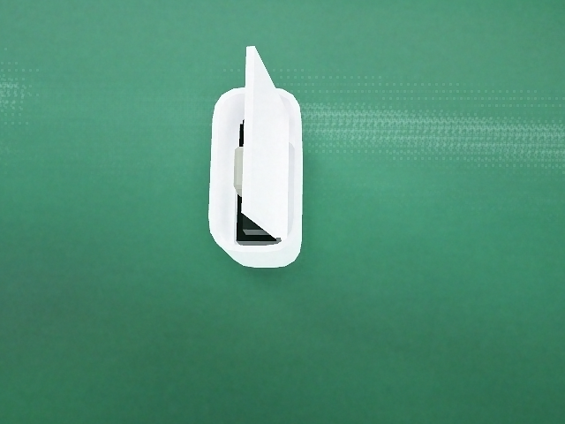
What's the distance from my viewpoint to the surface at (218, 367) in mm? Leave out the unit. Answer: 214
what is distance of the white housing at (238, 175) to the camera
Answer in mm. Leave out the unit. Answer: 181
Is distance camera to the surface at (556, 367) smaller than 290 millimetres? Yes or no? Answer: yes
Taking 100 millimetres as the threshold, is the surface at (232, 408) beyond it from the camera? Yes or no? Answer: yes
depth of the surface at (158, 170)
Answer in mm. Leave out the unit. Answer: 229
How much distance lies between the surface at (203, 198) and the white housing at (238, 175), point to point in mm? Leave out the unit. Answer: 48
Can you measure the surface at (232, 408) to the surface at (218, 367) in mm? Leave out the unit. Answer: 15
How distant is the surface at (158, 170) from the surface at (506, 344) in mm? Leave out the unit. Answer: 139
